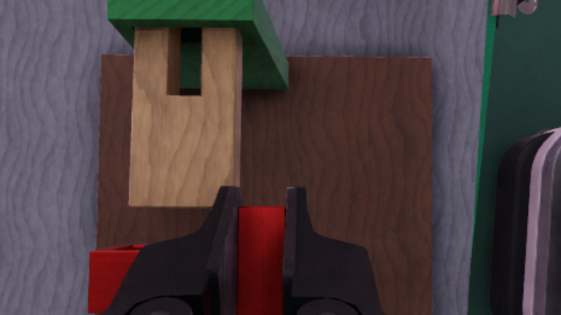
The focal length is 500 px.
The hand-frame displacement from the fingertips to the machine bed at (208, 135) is 2.1 cm to the left, 0.7 cm up and 4.0 cm forward.
